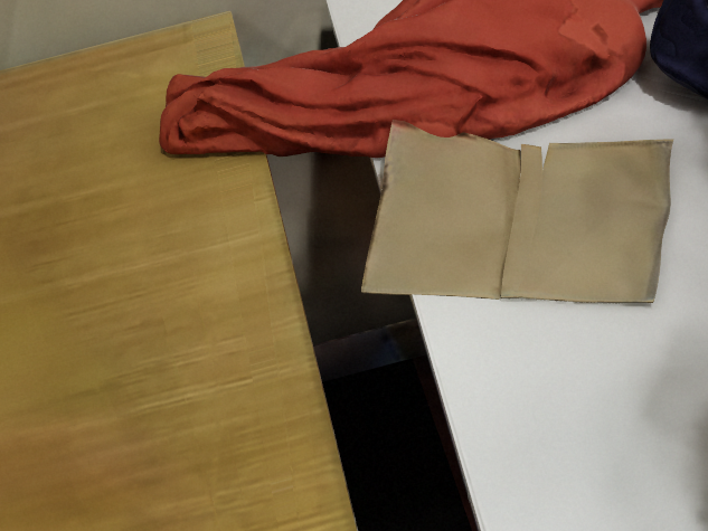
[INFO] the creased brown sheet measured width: 22.3 cm
